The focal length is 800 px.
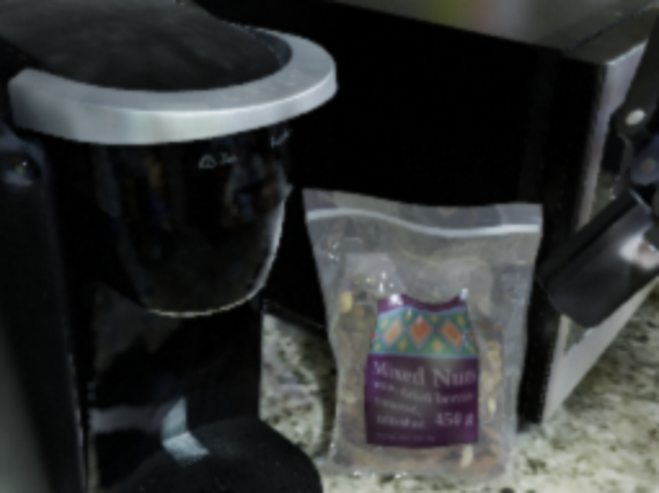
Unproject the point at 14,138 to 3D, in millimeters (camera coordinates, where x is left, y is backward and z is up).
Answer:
(136, -353, 47)

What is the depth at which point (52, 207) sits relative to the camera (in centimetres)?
37.8

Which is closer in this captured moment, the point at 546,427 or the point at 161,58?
the point at 161,58

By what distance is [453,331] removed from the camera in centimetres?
51.1

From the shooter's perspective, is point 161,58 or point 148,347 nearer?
point 161,58

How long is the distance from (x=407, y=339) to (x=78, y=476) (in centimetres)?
20.8

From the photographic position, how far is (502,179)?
1.625ft

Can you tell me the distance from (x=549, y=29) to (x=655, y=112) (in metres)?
0.274

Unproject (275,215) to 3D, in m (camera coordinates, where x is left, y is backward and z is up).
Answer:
(0.026, -0.388, 0.015)

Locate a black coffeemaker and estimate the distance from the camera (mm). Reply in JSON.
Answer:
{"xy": [71, 318], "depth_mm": 419}

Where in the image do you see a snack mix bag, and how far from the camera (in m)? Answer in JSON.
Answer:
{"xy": [440, 393], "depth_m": 0.514}

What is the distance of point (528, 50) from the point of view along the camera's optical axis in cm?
45.0

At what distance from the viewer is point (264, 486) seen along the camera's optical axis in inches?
20.01

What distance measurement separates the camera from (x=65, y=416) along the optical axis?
435 mm

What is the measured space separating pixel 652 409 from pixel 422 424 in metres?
0.213

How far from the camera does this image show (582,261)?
218 millimetres

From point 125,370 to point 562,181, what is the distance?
28.6 centimetres

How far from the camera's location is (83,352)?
1.471 feet

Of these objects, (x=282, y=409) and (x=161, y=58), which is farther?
(x=282, y=409)
